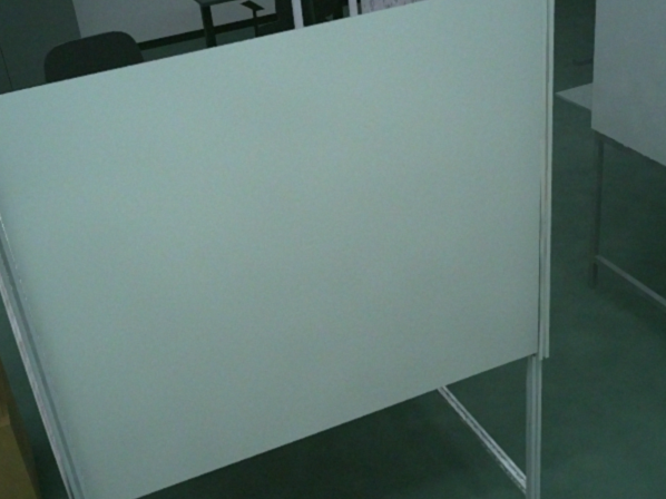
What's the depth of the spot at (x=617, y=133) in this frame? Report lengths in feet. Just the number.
11.2
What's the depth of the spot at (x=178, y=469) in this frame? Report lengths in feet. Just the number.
6.9
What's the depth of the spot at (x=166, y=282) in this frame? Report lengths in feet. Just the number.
6.2
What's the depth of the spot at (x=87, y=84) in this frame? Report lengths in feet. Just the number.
5.4
